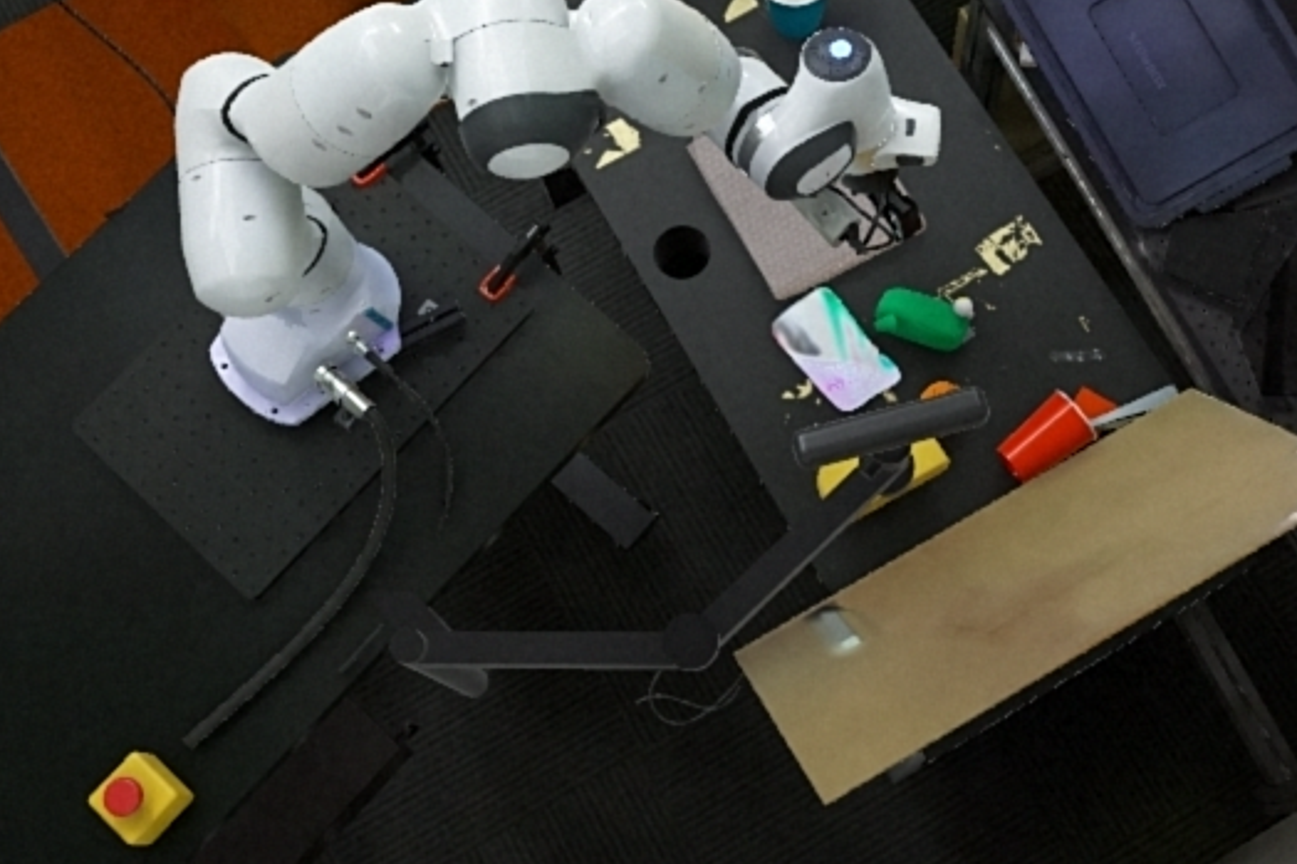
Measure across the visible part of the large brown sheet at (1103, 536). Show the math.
True size ≈ 63.2 cm
Endpoints: (778, 730), (1284, 430)
Apparent size = √((1284 - 778)² + (730 - 430)²) = 588 px
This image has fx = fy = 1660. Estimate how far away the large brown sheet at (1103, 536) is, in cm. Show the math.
Depth = focal length · true size / apparent size = 1660 · 63.2 / 588 = 178.4 cm
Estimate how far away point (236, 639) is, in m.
1.818
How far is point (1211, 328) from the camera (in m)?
1.969
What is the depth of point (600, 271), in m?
2.908
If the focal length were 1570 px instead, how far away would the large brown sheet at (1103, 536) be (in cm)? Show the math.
Depth = focal length · true size / apparent size = 1570 · 63.2 / 588 = 168.7 cm
